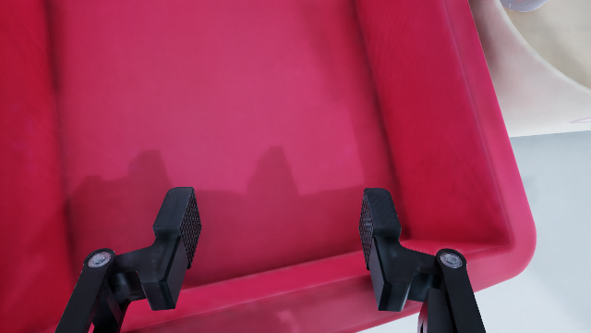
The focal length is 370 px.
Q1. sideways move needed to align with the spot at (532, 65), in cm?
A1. Right: 8.7 centimeters

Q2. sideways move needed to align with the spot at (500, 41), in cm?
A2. Right: 7.8 centimeters

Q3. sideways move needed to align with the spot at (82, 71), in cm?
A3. Left: 9.6 centimeters

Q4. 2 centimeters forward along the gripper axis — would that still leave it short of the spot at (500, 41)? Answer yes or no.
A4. Yes

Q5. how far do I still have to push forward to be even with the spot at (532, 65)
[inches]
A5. Roughly 1.4 inches

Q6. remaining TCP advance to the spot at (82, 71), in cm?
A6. Roughly 8.1 centimeters

